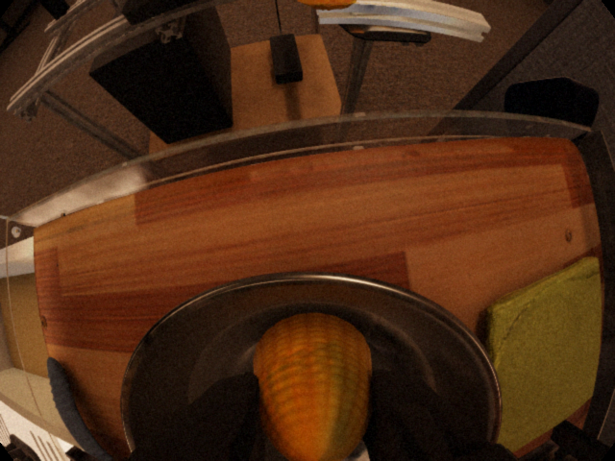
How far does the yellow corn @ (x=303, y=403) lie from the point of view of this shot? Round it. 4 centimeters
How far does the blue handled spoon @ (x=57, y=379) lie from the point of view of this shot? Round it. 8 centimeters
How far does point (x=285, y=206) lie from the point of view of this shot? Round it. 10 centimeters
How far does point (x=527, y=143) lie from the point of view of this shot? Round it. 11 centimeters
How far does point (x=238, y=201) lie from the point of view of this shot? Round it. 10 centimeters
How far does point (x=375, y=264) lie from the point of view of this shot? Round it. 10 centimeters
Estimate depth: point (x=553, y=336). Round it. 8 centimeters
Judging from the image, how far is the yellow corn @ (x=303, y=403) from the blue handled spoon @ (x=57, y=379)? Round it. 16 centimeters
